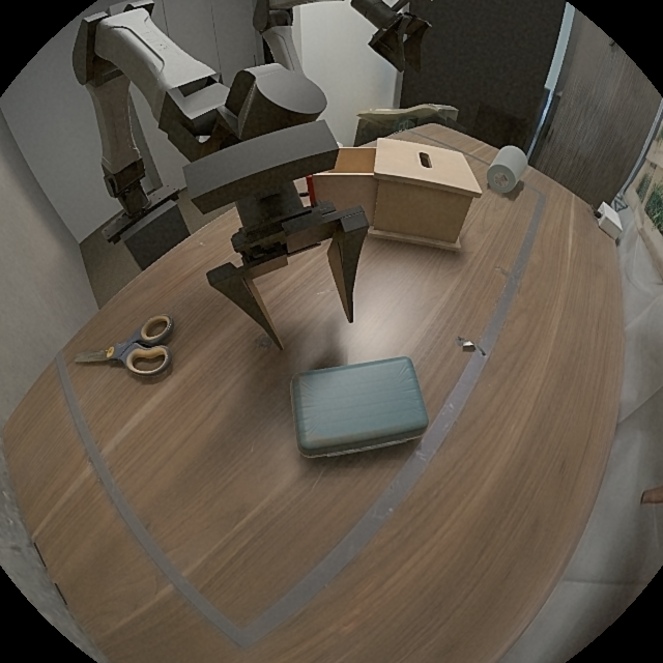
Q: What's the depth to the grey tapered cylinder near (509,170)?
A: Around 45.9 cm.
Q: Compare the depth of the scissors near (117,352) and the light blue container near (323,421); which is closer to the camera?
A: That would be the light blue container.
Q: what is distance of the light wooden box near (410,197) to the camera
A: About 34.4 cm from the camera.
